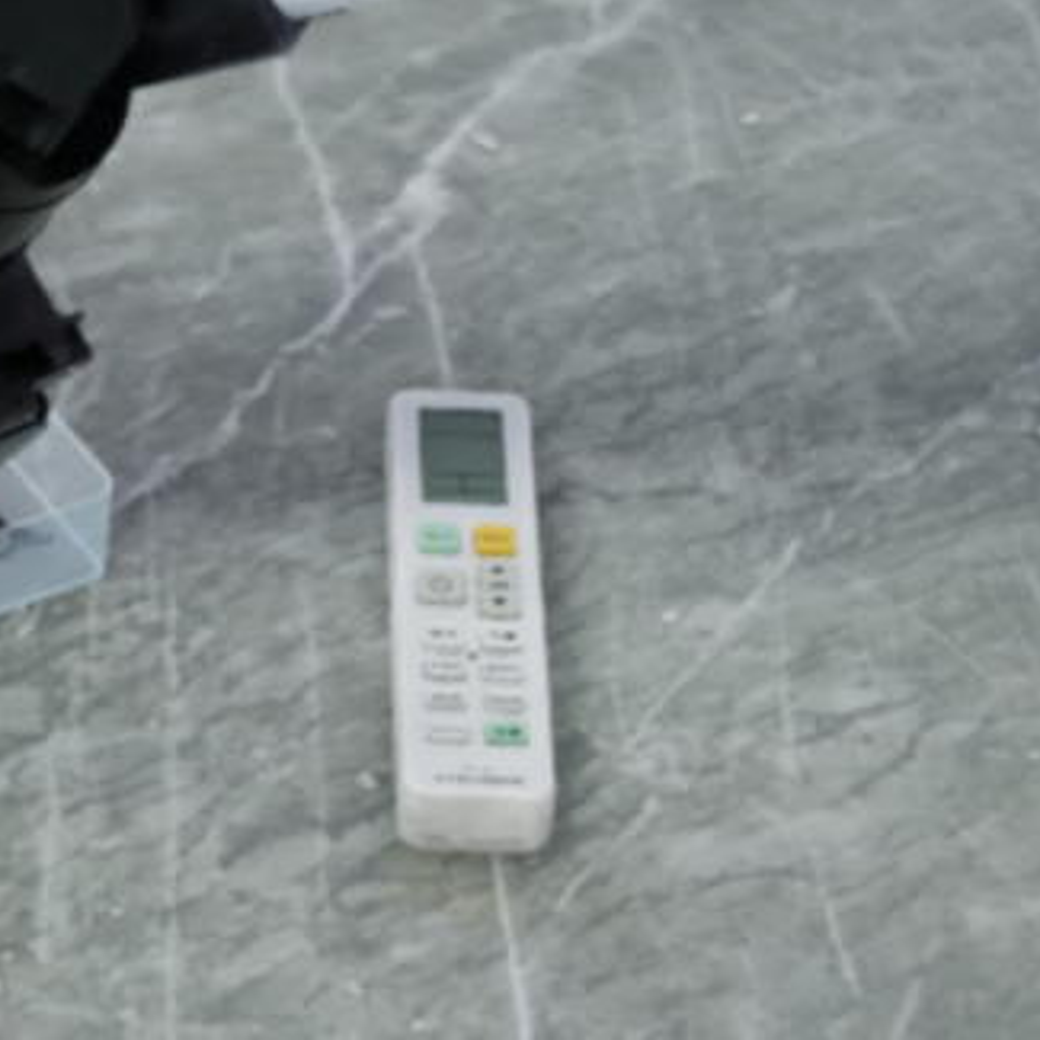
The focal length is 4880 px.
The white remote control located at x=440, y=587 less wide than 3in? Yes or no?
Yes
